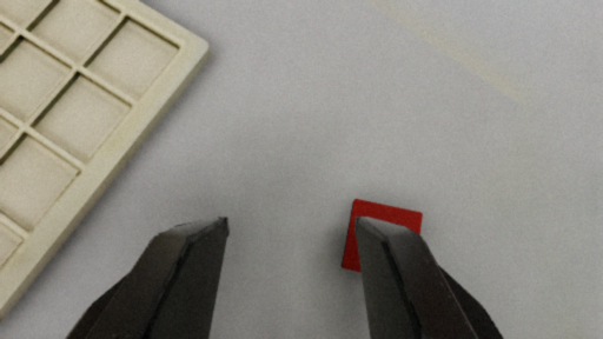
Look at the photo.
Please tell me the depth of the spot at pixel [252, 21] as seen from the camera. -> 0.150 m
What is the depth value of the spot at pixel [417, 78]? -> 0.144 m
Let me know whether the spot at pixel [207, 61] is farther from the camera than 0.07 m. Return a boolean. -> true
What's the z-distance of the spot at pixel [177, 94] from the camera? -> 0.139 m
